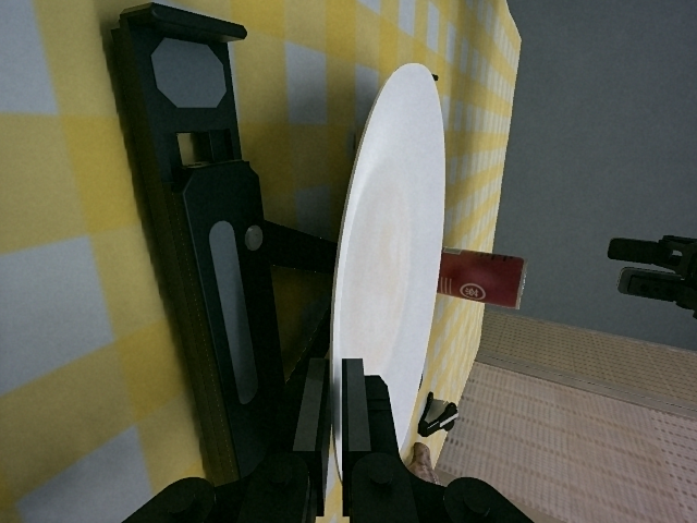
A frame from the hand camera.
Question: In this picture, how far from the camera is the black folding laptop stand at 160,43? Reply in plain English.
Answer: The depth of the black folding laptop stand at 160,43 is 8.5 cm.

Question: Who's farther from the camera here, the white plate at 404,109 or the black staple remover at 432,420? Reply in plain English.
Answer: Between the white plate at 404,109 and the black staple remover at 432,420, the more distant from the lens is the black staple remover.

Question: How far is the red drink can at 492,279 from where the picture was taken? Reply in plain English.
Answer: The range from the camera to the red drink can at 492,279 is 34.3 cm.

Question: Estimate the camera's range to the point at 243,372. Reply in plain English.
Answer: The point at 243,372 appears at a camera distance of 11.7 cm.

